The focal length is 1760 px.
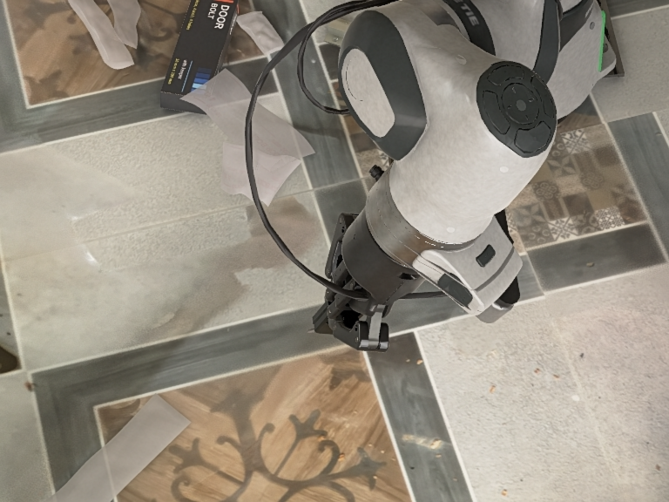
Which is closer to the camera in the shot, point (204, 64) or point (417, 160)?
point (417, 160)

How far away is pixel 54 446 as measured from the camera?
1.548m

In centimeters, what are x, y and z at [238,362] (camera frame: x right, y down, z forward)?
(-8.7, 10.1, 159.3)

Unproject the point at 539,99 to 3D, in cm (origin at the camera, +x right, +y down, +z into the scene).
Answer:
(14.7, -10.8, 125.5)

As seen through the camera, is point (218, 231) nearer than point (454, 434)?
No

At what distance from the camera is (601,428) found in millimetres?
1551

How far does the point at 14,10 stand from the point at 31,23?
2.6 cm

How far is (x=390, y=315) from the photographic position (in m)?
1.619

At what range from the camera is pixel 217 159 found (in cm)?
172.0

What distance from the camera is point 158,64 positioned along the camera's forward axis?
5.865 ft

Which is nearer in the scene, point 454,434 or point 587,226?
point 454,434

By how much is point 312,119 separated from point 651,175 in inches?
13.26

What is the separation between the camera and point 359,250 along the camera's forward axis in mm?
1391

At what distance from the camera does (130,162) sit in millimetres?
1719

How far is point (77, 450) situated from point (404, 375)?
0.979 feet

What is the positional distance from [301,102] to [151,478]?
0.434 m

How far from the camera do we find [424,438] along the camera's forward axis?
1548 millimetres

